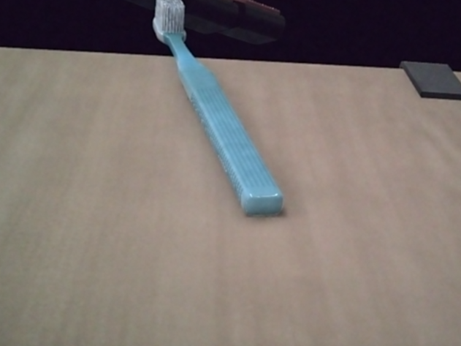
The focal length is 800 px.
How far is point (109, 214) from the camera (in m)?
0.213
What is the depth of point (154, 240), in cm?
20.3
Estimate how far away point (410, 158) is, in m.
0.263
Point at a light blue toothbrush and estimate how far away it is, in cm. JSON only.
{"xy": [231, 143], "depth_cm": 24.5}
